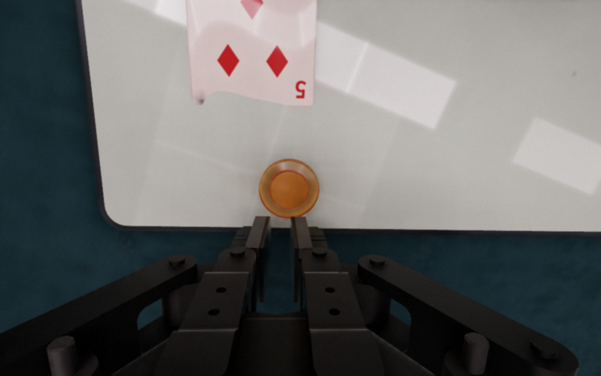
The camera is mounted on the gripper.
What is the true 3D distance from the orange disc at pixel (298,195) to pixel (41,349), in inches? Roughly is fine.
4 inches
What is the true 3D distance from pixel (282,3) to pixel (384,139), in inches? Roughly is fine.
3 inches
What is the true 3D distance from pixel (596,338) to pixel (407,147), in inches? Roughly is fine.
7 inches
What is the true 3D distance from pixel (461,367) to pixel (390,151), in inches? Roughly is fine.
4 inches
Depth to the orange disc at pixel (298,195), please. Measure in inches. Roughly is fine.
7 inches
